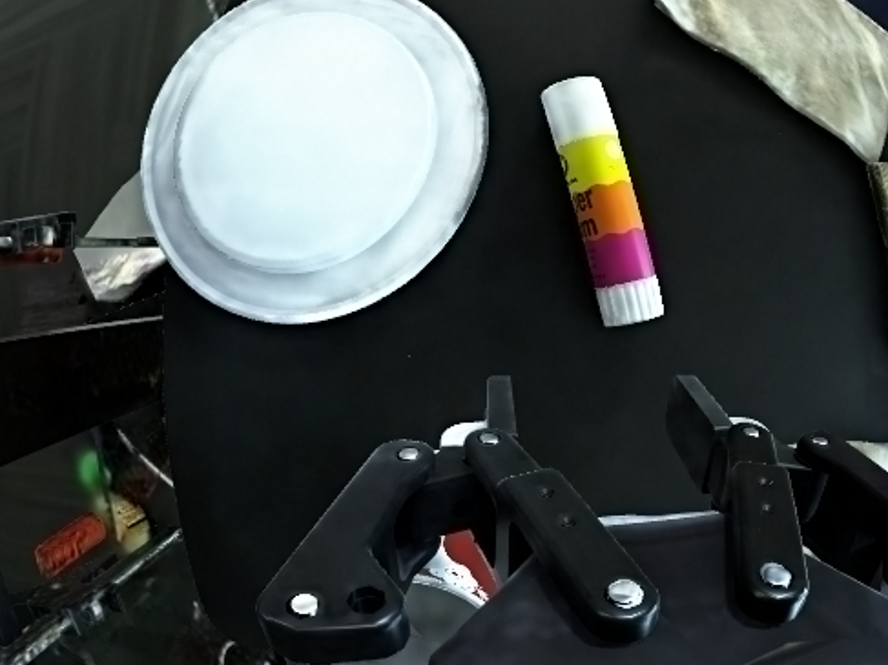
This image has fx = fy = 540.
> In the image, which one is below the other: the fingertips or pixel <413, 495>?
pixel <413, 495>
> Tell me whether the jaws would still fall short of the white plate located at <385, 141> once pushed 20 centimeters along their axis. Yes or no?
no
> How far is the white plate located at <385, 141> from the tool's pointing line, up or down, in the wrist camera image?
8.5 centimeters up
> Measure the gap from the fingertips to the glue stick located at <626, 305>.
around 7.8 centimeters
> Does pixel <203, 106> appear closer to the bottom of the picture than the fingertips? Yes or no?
no
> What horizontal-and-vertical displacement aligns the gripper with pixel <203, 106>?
18.1 centimeters left / 11.4 centimeters up
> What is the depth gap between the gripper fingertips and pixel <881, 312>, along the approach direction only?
around 10.0 centimeters
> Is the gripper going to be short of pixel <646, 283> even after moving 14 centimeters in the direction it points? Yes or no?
no
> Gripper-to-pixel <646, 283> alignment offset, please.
3.9 centimeters right / 2.3 centimeters up
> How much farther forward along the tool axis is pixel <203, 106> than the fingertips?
around 11.3 centimeters
